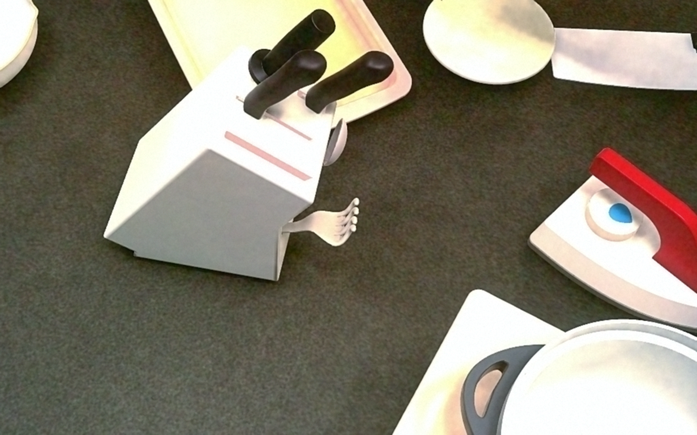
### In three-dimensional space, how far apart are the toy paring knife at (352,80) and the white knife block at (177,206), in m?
Best guess: 0.122 meters.

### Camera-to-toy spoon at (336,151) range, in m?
It's about 0.483 meters away.

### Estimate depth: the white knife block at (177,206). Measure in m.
The camera is 0.480 meters from the white knife block at (177,206).

